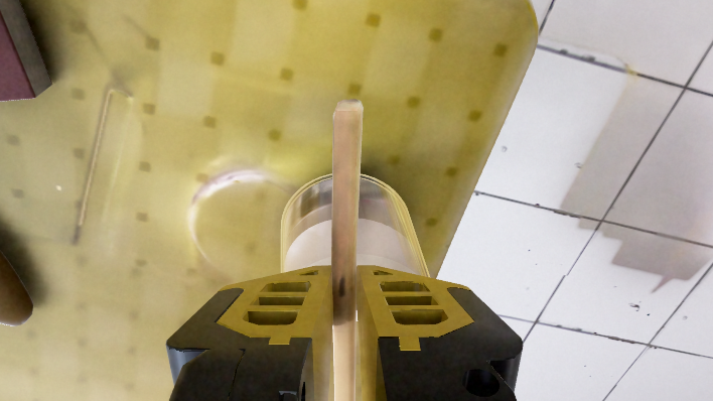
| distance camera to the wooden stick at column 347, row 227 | 14.0cm |
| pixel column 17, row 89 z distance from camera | 16.6cm |
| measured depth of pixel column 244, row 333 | 9.7cm |
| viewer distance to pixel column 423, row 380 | 8.7cm |
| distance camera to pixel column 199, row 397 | 7.7cm |
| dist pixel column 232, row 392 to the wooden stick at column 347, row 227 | 6.7cm |
